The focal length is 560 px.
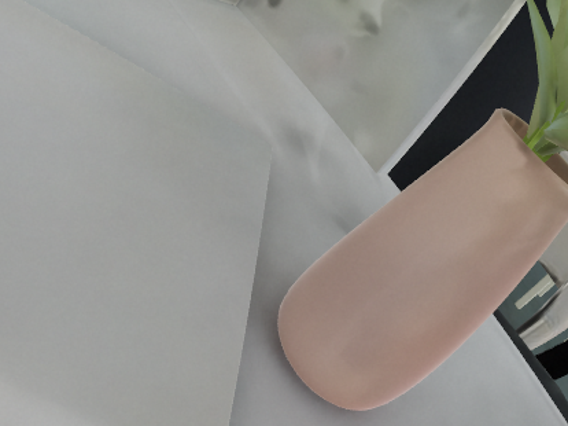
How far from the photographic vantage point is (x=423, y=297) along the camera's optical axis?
186 mm

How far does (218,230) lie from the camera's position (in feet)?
0.762

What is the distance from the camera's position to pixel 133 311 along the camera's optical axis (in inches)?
6.94

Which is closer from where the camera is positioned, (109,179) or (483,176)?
(483,176)

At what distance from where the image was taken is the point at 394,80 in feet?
1.311

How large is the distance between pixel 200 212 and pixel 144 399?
0.096 meters

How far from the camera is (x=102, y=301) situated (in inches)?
6.72

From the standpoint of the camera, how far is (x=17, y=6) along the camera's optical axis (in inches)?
10.19

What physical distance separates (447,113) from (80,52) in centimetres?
55.9

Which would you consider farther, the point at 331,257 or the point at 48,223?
the point at 331,257

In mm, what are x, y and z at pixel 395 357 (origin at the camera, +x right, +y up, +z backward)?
(41, -52, -196)

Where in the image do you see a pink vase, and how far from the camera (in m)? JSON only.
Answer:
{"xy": [394, 316], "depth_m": 0.191}

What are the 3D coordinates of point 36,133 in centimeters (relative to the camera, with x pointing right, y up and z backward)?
(-9.7, 3.0, -20.4)

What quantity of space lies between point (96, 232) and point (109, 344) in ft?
0.148

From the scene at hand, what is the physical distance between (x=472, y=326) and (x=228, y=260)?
0.320 ft

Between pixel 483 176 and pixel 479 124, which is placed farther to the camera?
pixel 479 124

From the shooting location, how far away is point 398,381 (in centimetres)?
20.4

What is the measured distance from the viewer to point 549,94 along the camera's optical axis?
167 mm
